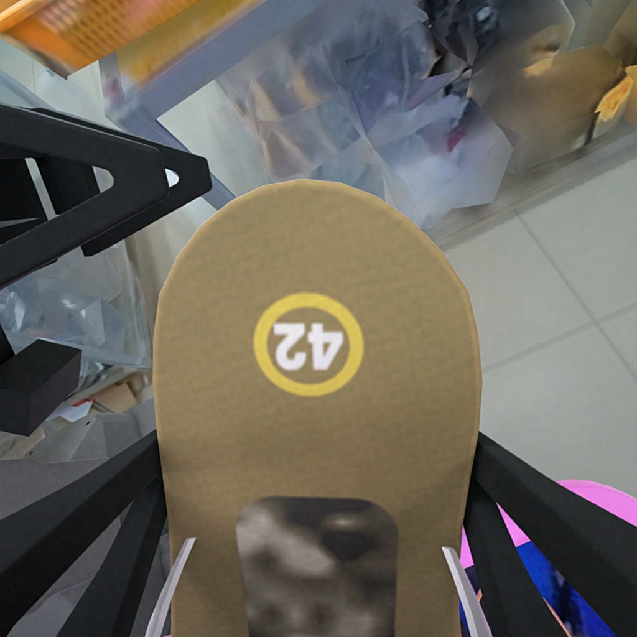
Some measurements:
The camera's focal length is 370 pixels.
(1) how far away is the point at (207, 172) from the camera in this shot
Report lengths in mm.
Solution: 177 millimetres
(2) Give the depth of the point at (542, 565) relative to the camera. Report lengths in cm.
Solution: 36.8 centimetres
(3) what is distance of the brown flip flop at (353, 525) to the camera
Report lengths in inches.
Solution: 3.9 inches
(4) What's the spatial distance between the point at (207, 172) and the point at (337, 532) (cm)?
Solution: 15.9 centimetres
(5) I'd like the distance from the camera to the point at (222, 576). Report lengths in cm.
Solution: 10.8 centimetres
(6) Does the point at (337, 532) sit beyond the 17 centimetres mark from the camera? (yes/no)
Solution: no
